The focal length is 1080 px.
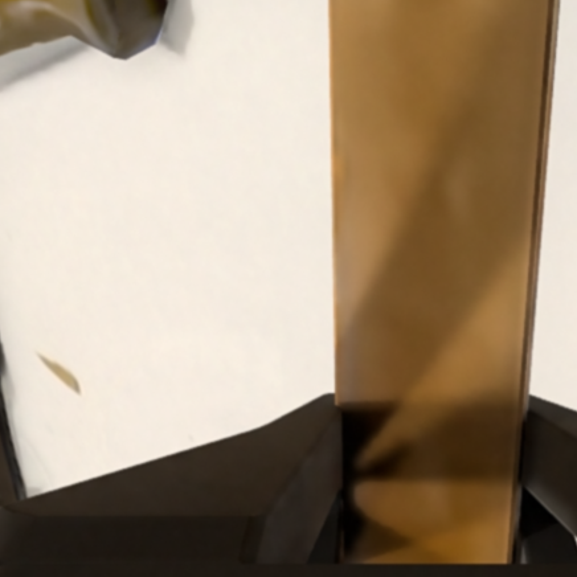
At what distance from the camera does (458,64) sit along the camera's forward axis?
0.343 feet

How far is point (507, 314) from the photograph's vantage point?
115 mm

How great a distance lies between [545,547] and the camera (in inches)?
5.07

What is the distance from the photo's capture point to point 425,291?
4.63 inches

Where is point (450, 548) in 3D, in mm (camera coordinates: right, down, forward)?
(20, 32, 133)

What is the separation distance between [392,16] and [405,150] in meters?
0.01

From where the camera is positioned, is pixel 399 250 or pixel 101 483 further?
pixel 399 250

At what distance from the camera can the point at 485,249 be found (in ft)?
0.37

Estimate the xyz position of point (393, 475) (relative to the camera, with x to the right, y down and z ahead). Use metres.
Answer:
(0.013, 0.023, 0.131)

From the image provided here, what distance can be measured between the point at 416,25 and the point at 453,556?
0.07 metres

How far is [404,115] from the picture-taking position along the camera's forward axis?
0.358ft

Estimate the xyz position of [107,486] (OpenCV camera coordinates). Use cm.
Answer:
(-1.3, 1.4, 8.1)

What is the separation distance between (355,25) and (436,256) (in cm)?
2.6

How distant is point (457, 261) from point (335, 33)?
2.7 centimetres

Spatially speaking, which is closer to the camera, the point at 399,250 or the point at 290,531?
the point at 290,531

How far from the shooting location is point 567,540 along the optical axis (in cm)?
12.9

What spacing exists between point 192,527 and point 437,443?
0.06m

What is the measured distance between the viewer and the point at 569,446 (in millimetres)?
104

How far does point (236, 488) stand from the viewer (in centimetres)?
7.9

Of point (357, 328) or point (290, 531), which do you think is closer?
point (290, 531)

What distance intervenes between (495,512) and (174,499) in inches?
2.45
